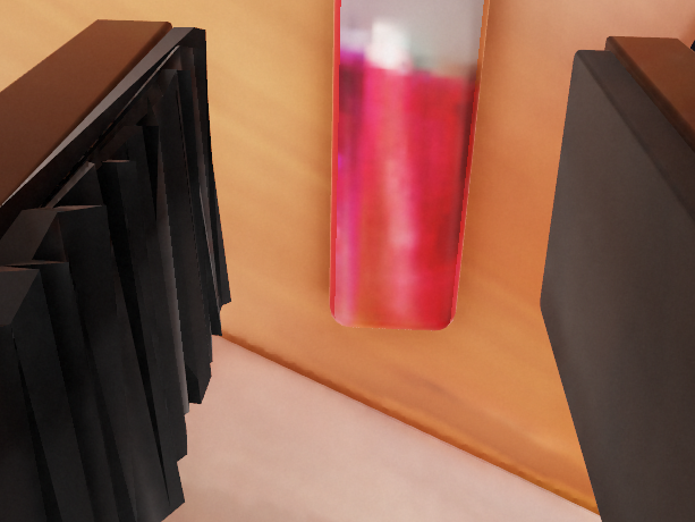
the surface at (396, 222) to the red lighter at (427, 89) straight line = 2.1cm
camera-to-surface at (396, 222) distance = 12.7cm
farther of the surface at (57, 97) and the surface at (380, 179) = The surface at (380, 179)
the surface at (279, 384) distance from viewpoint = 14.5cm
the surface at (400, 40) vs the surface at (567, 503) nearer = The surface at (400, 40)
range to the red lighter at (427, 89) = 11.7cm
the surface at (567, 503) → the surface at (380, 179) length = 8.1cm
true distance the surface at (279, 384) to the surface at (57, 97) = 9.4cm
